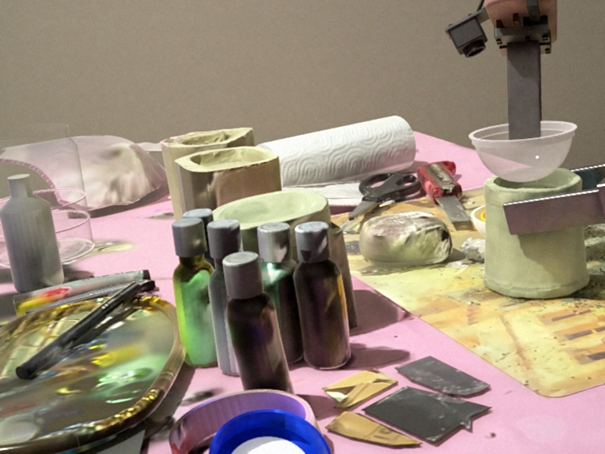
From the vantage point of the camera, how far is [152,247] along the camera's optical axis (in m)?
0.886

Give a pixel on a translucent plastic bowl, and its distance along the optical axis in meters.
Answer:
(556, 147), 0.638 meters

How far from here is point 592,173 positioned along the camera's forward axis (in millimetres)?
682

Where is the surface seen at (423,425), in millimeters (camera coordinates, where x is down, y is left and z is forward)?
(105, -64, 497)

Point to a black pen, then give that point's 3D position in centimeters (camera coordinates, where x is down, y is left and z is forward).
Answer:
(33, 363), at (8.7, 17.1, 59.3)

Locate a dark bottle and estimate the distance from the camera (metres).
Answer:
[320,326], 0.569 metres

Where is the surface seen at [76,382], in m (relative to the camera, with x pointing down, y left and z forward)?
(0.096, 0.140, 0.577)

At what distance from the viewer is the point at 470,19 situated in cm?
70.0

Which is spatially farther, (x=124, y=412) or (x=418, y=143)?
(x=418, y=143)

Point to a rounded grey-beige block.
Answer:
(387, 238)

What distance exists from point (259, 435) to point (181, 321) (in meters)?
0.162

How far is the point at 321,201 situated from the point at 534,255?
0.503 feet

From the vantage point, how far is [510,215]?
642 millimetres

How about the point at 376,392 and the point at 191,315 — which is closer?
the point at 376,392

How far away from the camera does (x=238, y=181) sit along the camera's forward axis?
0.761 metres

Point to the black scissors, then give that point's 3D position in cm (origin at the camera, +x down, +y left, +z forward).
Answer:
(395,180), at (-5.0, -9.9, 99.2)

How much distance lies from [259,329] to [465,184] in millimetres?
545

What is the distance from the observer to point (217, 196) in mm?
759

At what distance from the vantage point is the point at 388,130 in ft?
3.466

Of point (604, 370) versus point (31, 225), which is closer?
point (604, 370)

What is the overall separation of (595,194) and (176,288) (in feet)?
0.902

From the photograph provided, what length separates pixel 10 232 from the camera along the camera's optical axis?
772 mm
